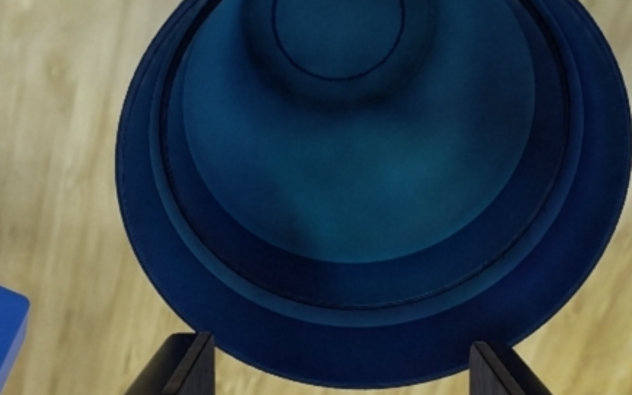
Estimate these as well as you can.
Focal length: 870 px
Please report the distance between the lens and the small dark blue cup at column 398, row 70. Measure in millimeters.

239 mm

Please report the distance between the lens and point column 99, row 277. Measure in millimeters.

289 mm

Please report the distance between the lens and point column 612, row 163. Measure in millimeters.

147 mm

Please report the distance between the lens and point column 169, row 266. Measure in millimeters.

155 mm

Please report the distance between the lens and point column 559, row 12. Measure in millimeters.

140 mm

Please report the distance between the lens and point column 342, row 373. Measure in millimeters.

163 mm

